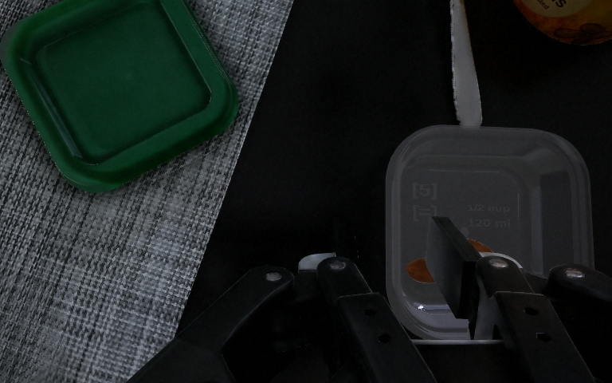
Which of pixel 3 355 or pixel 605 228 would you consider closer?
pixel 3 355

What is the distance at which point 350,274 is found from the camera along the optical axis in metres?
0.119

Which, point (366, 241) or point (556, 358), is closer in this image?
point (556, 358)

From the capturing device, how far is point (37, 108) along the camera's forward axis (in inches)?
7.67

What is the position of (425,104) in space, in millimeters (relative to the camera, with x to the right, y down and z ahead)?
(62, -44, 222)

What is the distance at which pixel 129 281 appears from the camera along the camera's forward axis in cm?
19.7

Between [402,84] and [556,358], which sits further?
[402,84]

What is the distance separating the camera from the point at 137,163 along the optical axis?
0.647 ft

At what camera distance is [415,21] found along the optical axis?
226 mm

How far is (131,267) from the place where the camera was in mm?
198

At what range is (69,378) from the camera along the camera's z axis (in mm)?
189

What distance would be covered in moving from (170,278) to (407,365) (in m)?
0.143

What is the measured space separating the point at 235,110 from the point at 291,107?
0.091 ft

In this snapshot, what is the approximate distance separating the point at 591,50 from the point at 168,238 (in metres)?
0.242

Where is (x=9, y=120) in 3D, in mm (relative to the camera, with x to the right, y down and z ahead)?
(-137, -33, 200)

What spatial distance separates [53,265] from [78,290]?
0.052 ft

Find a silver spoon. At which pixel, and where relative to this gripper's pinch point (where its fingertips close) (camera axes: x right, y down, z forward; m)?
(469,92), offset (0.051, -0.070, 0.048)

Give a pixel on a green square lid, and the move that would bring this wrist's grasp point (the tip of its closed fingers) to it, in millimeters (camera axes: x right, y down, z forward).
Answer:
(103, 80), offset (-127, -71, 31)

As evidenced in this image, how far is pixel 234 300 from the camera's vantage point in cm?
10.8
